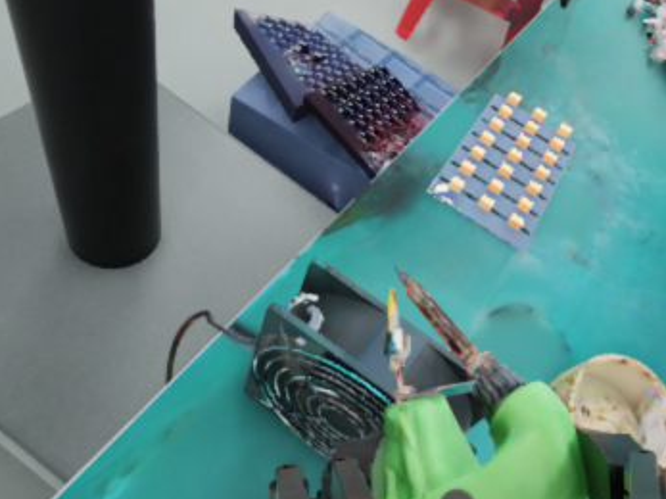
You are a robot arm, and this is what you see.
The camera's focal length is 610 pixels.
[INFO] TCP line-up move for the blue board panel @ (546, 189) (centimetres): right by 8.1, up by 12.3
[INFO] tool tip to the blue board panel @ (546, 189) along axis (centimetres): 33.7
